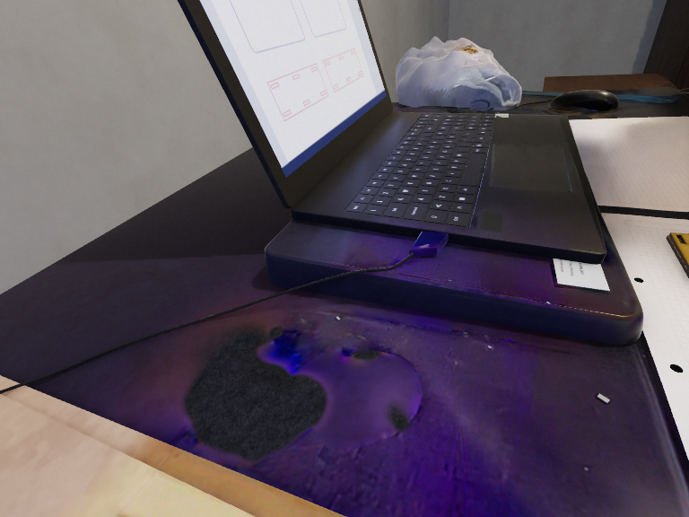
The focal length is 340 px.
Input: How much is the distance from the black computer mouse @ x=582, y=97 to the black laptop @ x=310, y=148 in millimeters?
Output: 524 mm
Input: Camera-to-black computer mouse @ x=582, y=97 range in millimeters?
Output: 591 mm
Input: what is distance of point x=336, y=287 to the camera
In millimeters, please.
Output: 283 mm
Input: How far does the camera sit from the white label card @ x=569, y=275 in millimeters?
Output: 241 mm
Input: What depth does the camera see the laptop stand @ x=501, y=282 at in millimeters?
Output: 244 mm
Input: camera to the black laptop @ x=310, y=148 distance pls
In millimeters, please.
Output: 368 mm
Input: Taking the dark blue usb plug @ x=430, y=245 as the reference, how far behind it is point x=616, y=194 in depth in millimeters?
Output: 87 mm
